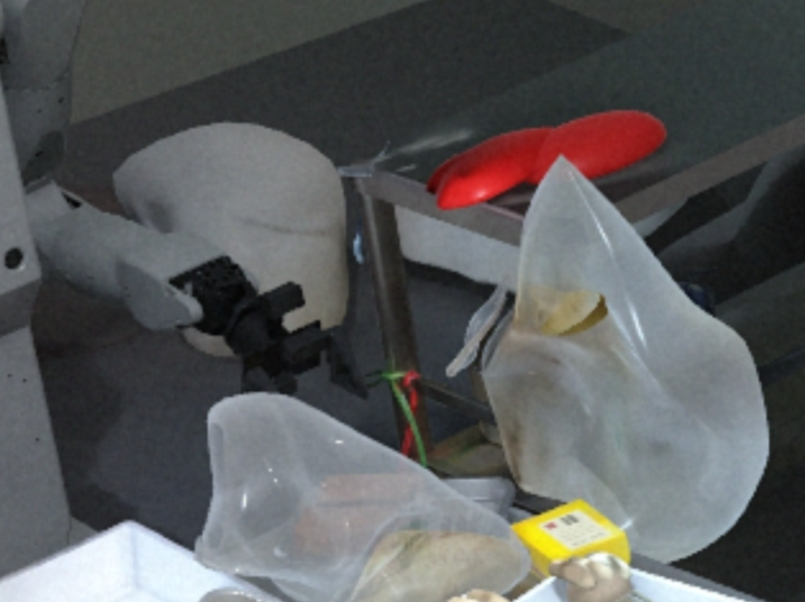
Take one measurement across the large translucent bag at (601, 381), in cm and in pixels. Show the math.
Real span: about 33.6 cm
Edge pixels: (518, 296), (735, 520)
Apparent span = sqrt((735 - 518)^2 + (520 - 296)^2) = 312 px
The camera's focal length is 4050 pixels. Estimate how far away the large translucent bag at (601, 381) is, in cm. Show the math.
Depth = focal length * real span / apparent span = 4050 * 33.6 / 312 = 436.2 cm
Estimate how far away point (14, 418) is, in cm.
467.2
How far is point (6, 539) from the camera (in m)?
4.707
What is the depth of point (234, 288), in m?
4.535
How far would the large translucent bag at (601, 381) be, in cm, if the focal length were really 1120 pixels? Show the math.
Depth = focal length * real span / apparent span = 1120 * 33.6 / 312 = 120.6 cm
